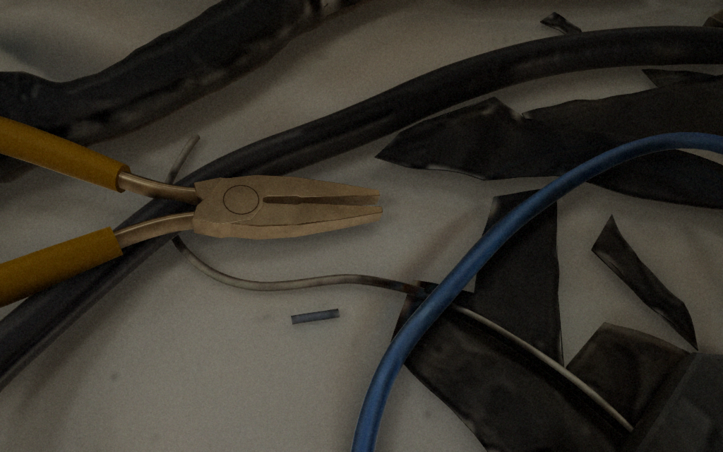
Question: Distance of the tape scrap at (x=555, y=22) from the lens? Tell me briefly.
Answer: The camera is 18.0 cm from the tape scrap at (x=555, y=22).

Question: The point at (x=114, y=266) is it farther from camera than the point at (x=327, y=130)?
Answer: nope

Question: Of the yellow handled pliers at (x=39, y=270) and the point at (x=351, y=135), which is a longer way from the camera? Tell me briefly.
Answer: It would be the point at (x=351, y=135).

